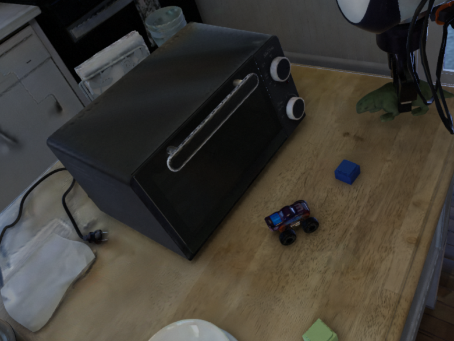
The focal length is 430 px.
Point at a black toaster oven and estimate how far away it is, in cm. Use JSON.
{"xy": [222, 118], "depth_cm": 61.8}
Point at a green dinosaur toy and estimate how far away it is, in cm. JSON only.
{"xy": [374, 98], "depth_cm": 72.8}
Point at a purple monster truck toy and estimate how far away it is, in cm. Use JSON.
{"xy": [278, 220], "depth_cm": 66.0}
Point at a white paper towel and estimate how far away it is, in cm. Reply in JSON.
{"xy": [52, 274], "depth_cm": 71.0}
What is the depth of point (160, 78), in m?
0.714
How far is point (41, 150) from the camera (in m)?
1.848
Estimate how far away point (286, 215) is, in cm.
65.6
